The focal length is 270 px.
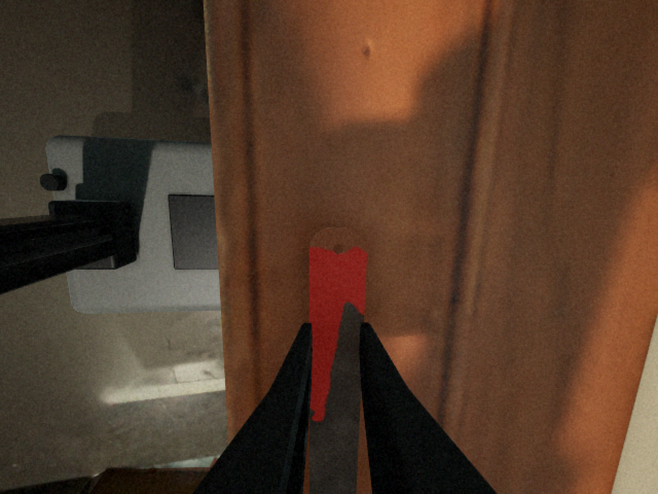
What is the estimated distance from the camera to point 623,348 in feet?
0.418

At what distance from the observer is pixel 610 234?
0.117 m

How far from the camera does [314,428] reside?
0.115 meters

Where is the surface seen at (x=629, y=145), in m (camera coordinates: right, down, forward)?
(0.123, -0.041, 0.110)

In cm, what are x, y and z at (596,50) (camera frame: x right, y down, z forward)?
(10.3, -7.5, 10.3)

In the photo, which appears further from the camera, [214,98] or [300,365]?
[214,98]

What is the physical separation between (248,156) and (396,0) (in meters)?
0.080

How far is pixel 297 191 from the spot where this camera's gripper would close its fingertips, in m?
0.059

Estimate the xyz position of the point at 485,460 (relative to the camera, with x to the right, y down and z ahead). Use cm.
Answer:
(8.1, 11.1, 13.9)

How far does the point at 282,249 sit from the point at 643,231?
0.157 meters

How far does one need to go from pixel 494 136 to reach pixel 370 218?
0.194 ft

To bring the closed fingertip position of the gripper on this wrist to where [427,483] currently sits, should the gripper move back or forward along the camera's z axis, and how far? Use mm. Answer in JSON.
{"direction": "back", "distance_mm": 58}

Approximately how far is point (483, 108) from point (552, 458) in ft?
0.579

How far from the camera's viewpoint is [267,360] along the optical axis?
0.128m

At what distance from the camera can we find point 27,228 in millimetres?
433

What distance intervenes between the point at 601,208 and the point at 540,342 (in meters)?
0.065

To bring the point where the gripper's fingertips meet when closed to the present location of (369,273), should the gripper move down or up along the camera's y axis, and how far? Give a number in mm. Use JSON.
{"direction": "up", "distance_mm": 22}

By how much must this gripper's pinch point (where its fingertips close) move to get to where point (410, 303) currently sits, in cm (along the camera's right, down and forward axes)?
(3.5, -0.8, 1.7)

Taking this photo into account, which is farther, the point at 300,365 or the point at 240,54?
the point at 240,54

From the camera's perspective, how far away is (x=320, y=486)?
0.121 meters

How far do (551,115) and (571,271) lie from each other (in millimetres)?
67

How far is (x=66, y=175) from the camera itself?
25.89 inches

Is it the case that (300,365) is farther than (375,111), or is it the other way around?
(375,111)

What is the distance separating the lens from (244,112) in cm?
10.7

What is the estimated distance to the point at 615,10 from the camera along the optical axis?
0.101m
